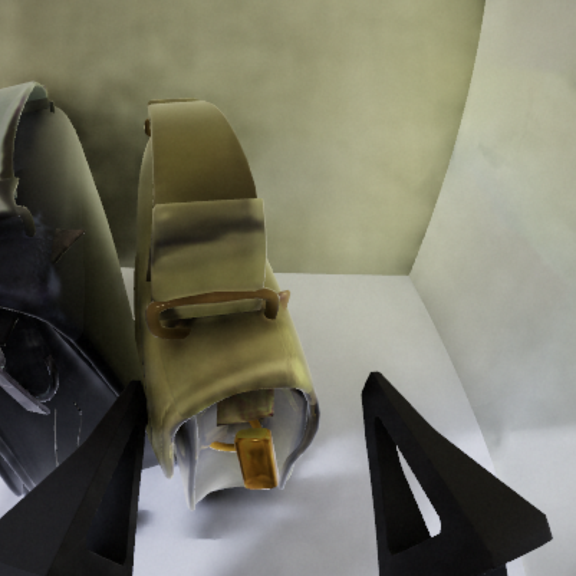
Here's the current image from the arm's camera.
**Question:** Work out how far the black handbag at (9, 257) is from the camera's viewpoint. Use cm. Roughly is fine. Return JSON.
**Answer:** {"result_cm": 8}

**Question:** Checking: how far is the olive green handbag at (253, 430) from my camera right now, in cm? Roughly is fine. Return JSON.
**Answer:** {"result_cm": 8}

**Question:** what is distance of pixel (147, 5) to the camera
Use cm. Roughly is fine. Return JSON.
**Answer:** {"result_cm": 18}

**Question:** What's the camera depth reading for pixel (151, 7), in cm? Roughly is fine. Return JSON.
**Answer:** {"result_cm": 18}

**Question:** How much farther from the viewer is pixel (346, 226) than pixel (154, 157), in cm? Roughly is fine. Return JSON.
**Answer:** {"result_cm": 23}

